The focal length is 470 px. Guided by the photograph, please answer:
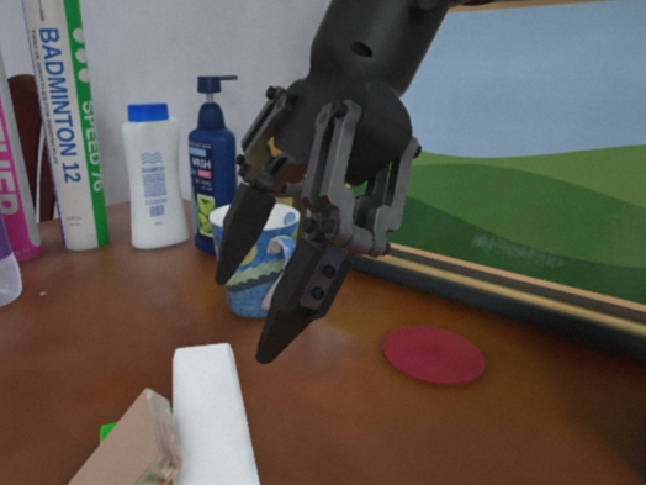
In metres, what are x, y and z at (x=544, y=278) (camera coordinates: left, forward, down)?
(-0.213, 0.499, 0.035)

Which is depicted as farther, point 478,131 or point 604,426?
point 478,131

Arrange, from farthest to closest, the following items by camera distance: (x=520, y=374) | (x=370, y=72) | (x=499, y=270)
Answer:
(x=499, y=270), (x=520, y=374), (x=370, y=72)

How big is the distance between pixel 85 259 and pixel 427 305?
0.448 metres

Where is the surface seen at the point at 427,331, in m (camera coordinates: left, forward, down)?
(-0.098, 0.481, 0.087)

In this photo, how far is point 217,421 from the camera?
0.259 m

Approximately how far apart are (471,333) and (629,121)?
23.2 centimetres

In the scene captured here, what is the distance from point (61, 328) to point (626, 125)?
56.3 cm

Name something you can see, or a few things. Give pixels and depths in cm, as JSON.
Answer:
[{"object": "white shampoo bottle", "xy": [149, 174], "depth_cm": 61.4}, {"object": "white rectangular block", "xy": [215, 432], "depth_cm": 25.1}]

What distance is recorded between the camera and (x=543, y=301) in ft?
1.614

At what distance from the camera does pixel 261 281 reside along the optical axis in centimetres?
46.7

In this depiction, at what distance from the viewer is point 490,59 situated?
0.507 m

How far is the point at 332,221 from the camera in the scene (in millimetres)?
172

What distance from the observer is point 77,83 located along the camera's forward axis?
0.568 meters

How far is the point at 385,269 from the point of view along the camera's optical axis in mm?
577

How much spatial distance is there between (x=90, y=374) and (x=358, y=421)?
23.1cm

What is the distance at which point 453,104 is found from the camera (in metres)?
0.528

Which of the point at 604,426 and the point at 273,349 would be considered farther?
the point at 604,426
